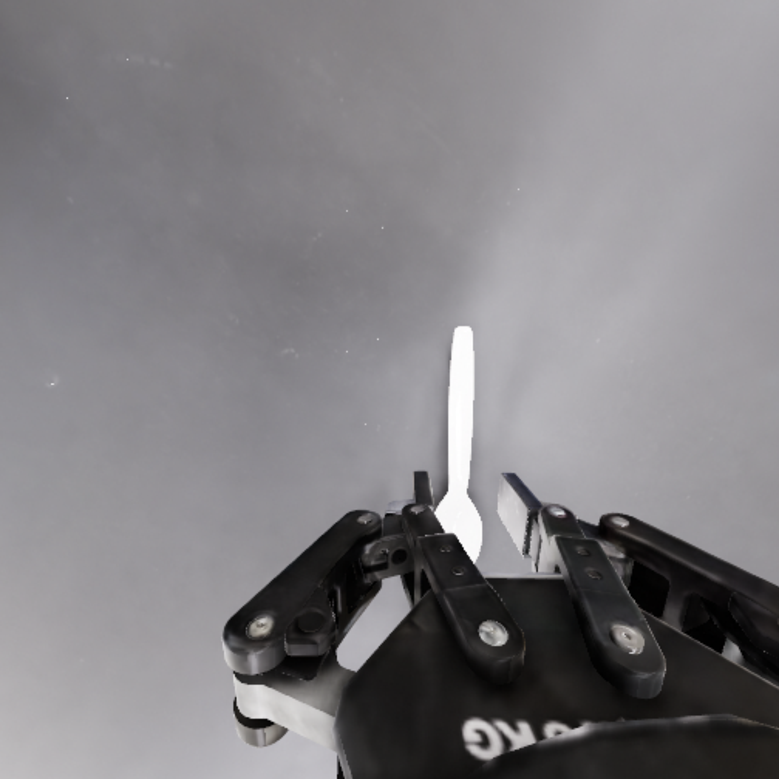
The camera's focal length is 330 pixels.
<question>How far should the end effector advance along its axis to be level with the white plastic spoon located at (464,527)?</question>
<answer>2.8 centimeters</answer>
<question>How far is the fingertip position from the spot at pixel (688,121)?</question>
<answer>19.5 centimeters</answer>
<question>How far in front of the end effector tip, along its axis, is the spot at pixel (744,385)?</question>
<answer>2.7 centimeters</answer>
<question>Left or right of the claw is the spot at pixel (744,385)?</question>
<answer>right</answer>
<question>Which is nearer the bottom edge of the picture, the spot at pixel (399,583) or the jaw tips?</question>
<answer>the spot at pixel (399,583)</answer>
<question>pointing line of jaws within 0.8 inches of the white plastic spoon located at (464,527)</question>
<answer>no</answer>
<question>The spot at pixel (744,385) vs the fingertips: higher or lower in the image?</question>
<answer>higher</answer>
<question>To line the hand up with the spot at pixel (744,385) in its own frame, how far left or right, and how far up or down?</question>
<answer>15.3 centimeters to the right, 4.8 centimeters up</answer>
